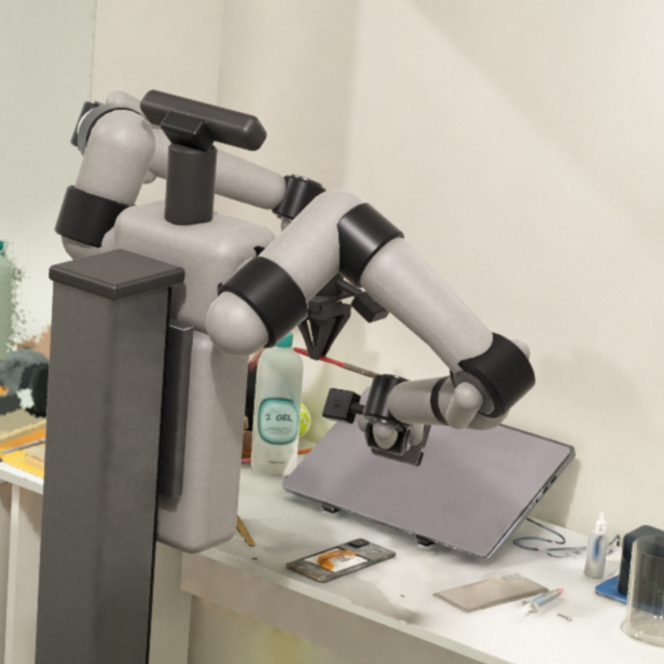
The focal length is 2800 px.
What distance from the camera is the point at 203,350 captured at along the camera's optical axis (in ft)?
11.091

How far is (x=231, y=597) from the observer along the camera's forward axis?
4.377 meters

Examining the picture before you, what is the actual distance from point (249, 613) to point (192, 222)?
1.129 m

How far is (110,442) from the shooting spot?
3323mm

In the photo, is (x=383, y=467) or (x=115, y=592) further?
(x=383, y=467)

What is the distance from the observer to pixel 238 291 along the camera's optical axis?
3.285 metres

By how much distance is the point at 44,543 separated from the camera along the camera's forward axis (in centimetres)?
341.6

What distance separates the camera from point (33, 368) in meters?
4.102

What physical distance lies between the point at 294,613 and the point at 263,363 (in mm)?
454

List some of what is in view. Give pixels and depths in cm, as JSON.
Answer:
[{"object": "phone back cover", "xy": [500, 588], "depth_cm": 375.8}, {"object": "green plastic bottle", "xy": [278, 460], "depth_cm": 409.3}, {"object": "open grey phone", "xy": [319, 566], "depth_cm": 376.8}]

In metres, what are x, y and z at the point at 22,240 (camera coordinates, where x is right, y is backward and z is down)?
(-0.445, -4.012, -0.131)

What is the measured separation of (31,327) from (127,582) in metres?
0.754

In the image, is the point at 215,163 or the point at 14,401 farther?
the point at 14,401

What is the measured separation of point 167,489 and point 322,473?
62.2 cm

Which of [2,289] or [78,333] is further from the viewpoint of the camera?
[2,289]

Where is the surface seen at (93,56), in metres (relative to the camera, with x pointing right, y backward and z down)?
(-0.345, -4.032, -0.397)

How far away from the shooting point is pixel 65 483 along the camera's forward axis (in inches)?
132.82

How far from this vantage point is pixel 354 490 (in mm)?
3983
